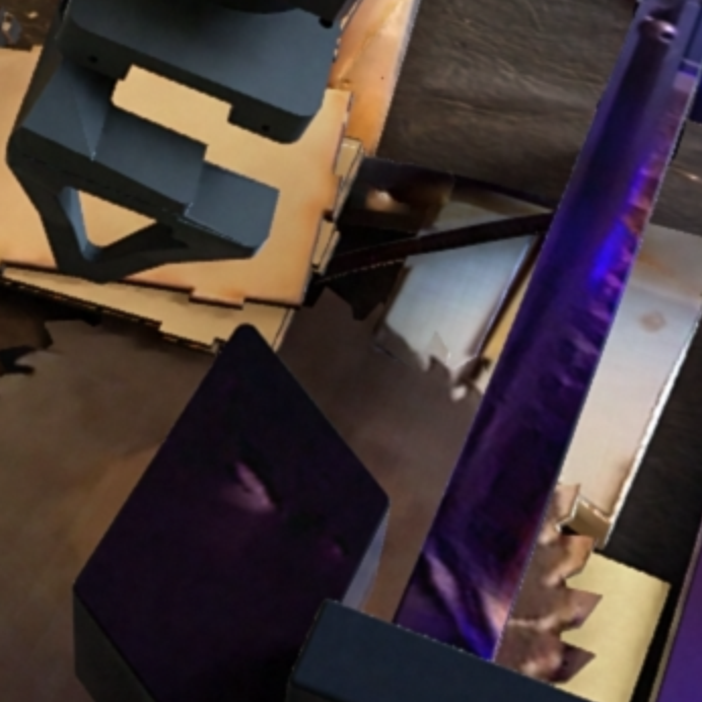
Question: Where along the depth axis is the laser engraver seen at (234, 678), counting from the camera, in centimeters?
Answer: 36.7

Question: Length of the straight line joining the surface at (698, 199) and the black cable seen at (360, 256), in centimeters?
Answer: 12.0

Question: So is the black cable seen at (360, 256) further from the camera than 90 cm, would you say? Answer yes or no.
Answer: No.

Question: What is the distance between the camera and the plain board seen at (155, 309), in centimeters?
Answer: 52.8

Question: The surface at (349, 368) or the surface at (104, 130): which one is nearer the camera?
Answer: surface at (104, 130)

